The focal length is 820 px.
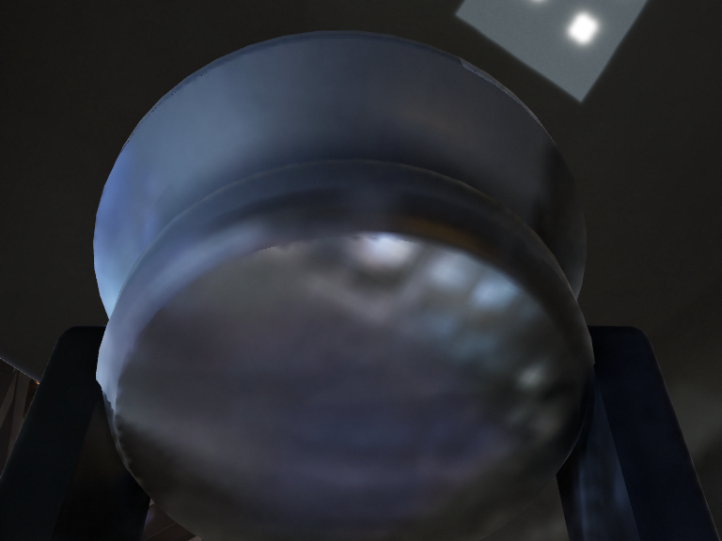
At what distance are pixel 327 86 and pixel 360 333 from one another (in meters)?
0.03

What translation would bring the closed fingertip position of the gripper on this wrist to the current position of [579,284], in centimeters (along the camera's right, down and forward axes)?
(2.9, -1.0, 0.8)

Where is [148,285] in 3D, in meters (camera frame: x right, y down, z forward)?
(-0.018, 0.001, 0.071)

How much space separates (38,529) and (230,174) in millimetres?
38

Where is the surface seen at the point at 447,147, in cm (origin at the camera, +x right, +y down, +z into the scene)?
(0.9, -1.3, 8.6)

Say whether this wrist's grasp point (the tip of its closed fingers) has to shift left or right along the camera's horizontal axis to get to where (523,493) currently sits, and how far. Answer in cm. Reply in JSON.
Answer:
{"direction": "right", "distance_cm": 1.8}

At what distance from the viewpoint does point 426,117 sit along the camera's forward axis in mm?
86

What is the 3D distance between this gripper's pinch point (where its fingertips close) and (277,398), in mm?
22

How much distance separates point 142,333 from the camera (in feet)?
0.23

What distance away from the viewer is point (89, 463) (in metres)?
0.07

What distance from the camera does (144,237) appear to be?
0.09 meters

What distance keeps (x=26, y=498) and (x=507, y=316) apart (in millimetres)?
43

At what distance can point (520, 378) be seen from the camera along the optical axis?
0.246ft

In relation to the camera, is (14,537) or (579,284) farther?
(579,284)

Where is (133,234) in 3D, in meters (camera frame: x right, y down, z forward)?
(-0.026, -0.004, 0.093)

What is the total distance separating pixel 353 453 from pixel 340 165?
2.7 centimetres

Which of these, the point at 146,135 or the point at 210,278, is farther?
the point at 146,135

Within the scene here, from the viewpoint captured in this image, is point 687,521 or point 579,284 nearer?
point 687,521

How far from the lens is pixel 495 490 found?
0.273 ft

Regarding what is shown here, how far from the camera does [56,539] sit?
0.07 metres

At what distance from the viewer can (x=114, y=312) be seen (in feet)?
0.24

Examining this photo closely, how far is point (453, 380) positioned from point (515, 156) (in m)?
0.03

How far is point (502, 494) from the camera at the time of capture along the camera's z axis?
0.08m
